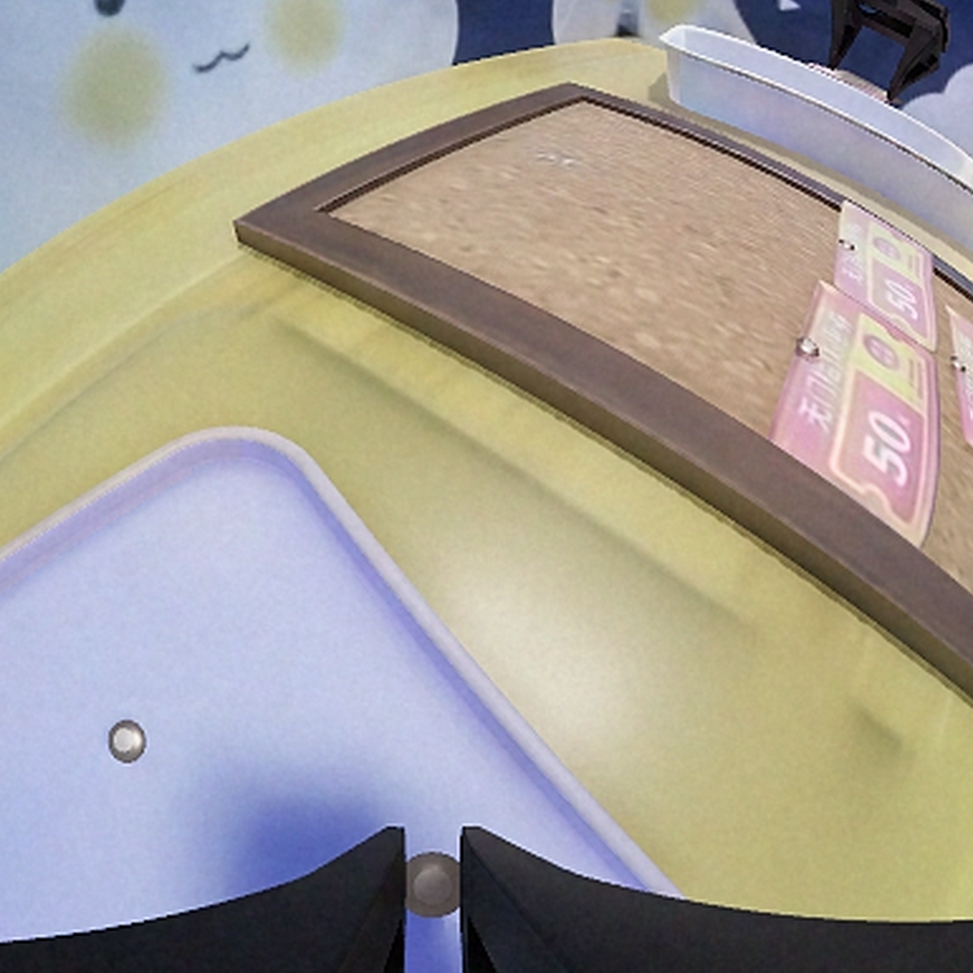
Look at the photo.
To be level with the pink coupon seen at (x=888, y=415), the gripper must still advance 79 mm.
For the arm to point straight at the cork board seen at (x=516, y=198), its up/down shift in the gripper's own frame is 198 mm up.
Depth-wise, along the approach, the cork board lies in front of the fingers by 143 mm.
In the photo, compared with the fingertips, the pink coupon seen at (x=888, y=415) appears higher.
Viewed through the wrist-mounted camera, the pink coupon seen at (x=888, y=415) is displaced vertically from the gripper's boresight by 87 mm up.
